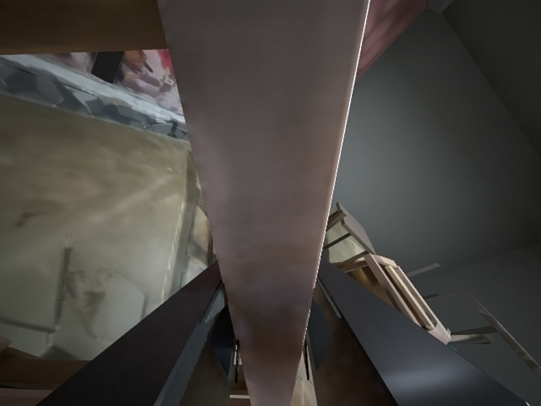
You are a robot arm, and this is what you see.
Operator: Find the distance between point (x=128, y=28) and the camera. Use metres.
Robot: The camera is 0.031 m from point (x=128, y=28).
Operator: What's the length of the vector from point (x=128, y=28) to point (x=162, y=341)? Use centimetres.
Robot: Best guess: 6.5 cm.
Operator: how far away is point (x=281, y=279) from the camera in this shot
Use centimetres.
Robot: Roughly 4.8 cm from the viewpoint.
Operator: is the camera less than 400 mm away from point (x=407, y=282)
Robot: no
